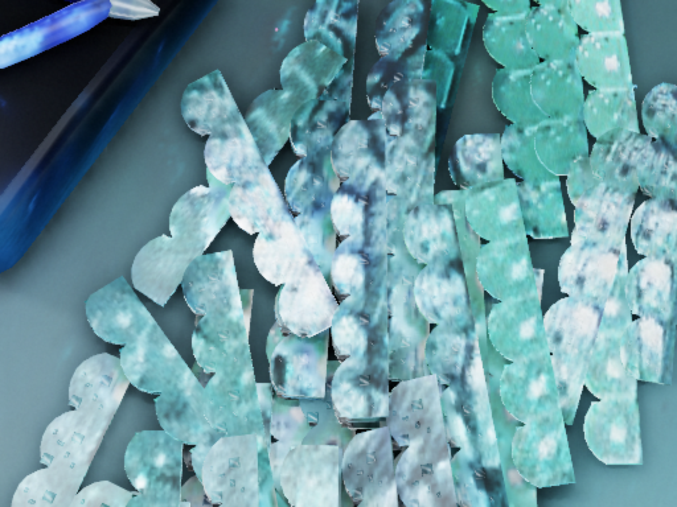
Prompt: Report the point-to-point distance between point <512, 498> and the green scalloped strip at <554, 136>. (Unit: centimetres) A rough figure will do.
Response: 16 cm

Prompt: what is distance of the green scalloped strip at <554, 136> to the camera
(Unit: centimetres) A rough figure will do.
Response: 99 cm

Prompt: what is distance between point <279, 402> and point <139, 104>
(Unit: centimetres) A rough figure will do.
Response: 15 cm

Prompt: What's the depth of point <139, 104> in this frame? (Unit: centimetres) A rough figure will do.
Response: 101 cm

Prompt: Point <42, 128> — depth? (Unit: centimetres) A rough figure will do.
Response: 95 cm

